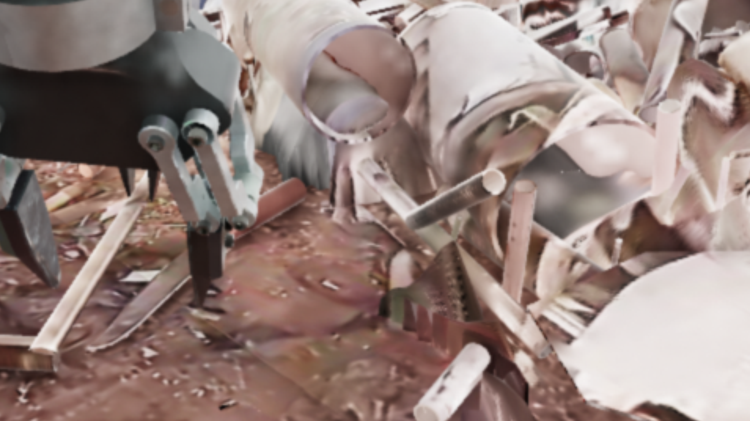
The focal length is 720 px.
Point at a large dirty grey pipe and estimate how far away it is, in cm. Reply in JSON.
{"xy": [304, 24], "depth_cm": 59.9}
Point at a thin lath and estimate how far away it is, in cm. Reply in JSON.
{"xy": [113, 241], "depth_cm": 43.5}
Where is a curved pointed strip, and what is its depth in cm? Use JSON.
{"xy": [137, 305], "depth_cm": 52.2}
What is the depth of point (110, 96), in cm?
20.4
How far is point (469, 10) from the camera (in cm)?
66.2
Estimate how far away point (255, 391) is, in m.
0.464
